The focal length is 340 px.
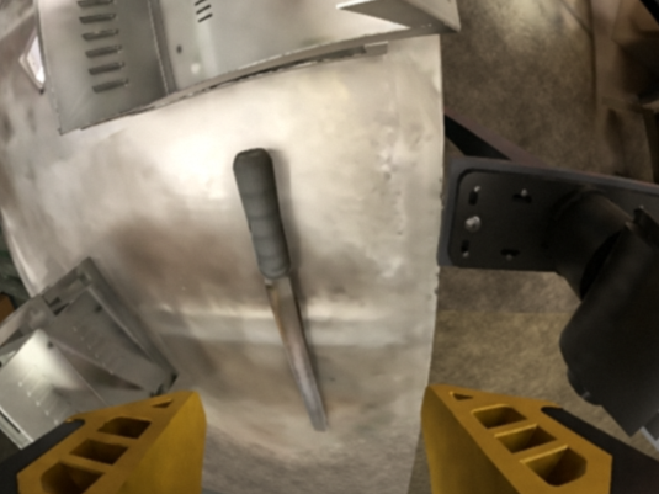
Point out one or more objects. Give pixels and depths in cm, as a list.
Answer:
- sheet steel casing (32, 382): 22.8 cm

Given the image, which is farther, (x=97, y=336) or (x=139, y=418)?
(x=97, y=336)

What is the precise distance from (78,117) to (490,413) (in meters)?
0.254

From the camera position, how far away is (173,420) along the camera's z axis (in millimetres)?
66

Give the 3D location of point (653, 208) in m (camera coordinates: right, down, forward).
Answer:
(0.250, -0.028, 0.181)

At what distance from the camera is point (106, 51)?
0.577 ft

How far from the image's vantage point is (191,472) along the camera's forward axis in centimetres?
7.0

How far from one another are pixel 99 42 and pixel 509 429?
283mm

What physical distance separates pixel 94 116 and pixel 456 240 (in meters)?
0.258

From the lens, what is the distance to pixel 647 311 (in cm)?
9.1

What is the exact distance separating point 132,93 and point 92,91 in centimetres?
3.2

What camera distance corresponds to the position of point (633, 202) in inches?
7.22

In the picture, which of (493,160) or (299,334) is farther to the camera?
(299,334)

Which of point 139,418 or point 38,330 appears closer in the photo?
point 139,418

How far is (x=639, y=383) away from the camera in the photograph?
0.090 m

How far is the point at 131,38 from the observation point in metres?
0.187

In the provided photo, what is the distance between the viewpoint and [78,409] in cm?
26.4

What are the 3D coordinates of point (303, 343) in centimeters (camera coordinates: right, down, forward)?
(-2.7, 10.2, 35.6)
